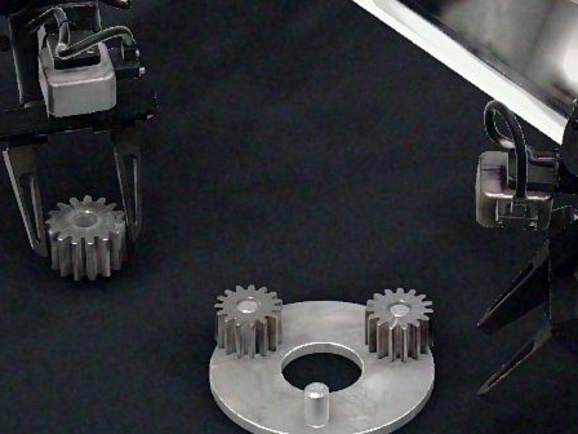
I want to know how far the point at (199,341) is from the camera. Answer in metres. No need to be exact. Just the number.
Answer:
2.8
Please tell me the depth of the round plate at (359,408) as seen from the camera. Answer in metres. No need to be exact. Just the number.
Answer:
2.7
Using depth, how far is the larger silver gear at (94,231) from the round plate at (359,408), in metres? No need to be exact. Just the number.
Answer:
0.2
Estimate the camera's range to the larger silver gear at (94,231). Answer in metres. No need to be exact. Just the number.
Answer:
2.8
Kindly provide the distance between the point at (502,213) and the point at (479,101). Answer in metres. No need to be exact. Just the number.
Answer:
0.4
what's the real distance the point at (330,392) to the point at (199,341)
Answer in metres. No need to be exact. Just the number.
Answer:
0.1
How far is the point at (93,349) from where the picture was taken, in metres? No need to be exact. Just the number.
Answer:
2.8
